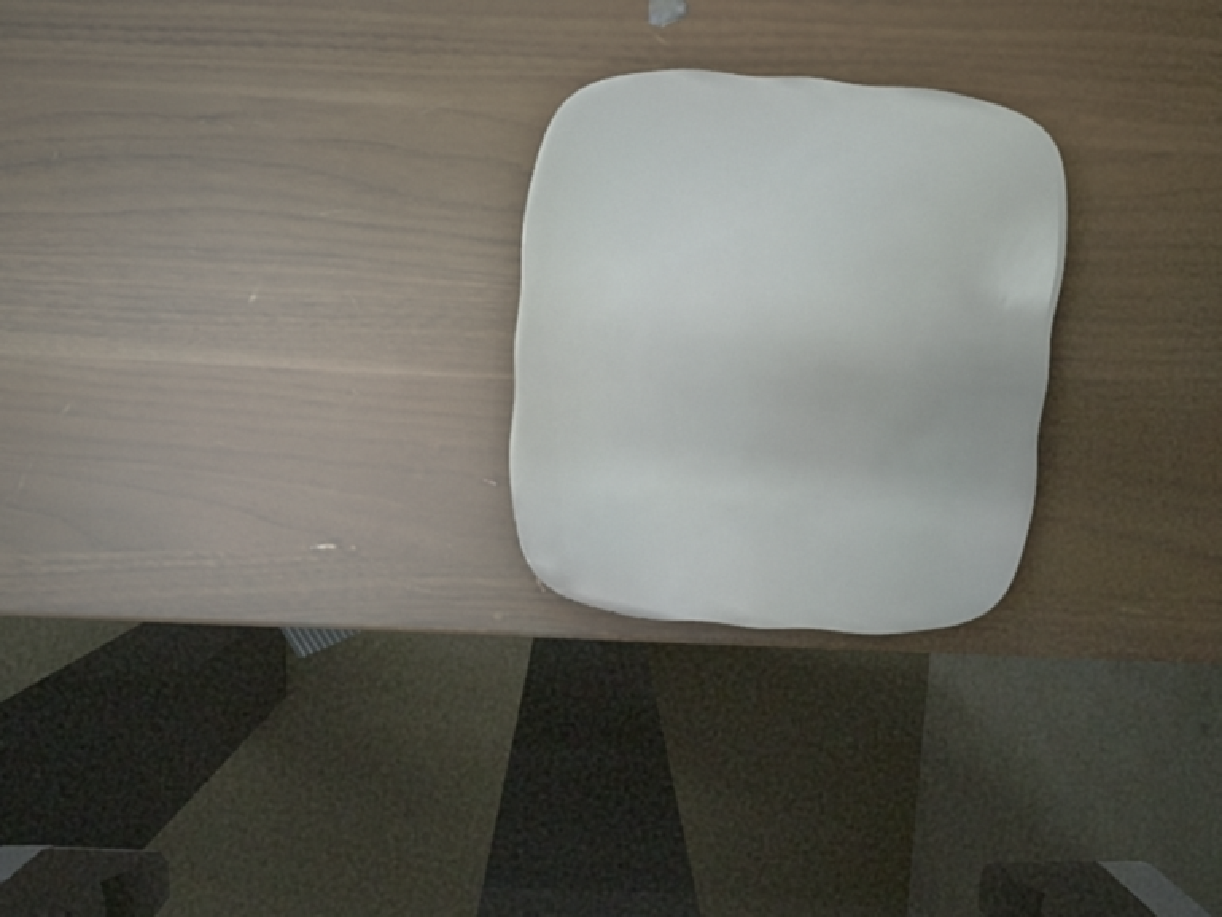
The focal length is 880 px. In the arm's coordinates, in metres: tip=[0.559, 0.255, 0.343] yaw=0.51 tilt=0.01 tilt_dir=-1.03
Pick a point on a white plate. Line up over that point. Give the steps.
White plate: pixel (842, 355)
Going straight down, the gripper lands at: (585, 505)
Offset right in the image ≈ 0.104 m
Offset up in the image ≈ 0.062 m
Image right, in the arm's axes = (cos(yaw), sin(yaw)) = (cos(0.51), sin(0.51)) = (0.873, 0.488)
Image up, in the arm's axes = (-sin(yaw), cos(yaw)) = (-0.488, 0.873)
Move = offset right · image right + offset up · image up = 0.104 · (0.873, 0.488) + 0.062 · (-0.488, 0.873) = (0.061, 0.105) m
Goal = tip + move = (0.559, 0.255) + (0.061, 0.105) = (0.620, 0.360) m
Length of the move = √(0.061² + 0.105²) = 0.121 m
Lined up to begin with (within 0.02 m)? 0.121 ≥ 0.02, so no
